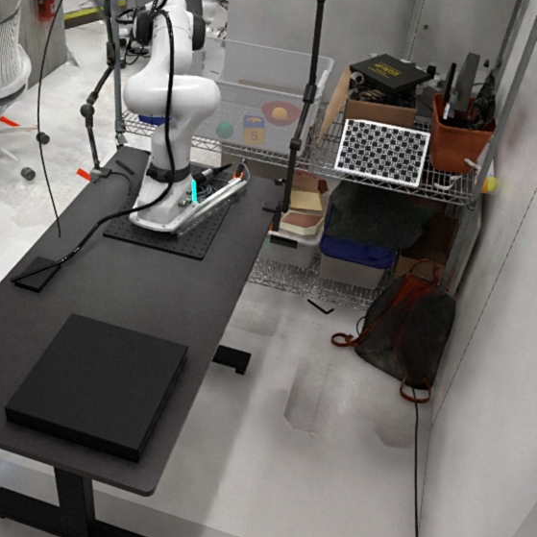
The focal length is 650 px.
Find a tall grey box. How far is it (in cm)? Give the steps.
Location: (470, 72)
Edges: (456, 114), (472, 52)
Span in the image = sqrt((472 - 456)^2 + (114 - 52)^2) = 64 px
Physical span: about 21.8 cm
Distance = focal length * physical span / span in the image = 650 * 21.8 / 64 = 221.4 cm
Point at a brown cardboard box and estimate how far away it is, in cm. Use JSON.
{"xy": [383, 111], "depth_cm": 233.0}
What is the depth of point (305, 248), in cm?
273.8
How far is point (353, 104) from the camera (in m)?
2.338
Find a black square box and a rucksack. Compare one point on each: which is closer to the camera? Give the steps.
Black square box: at (102, 364), depth: about 145.7 cm
Rucksack: at (402, 310), depth: about 246.3 cm
Compare the depths: 145.7 < 246.3
Answer: black square box
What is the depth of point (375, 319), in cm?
257.4
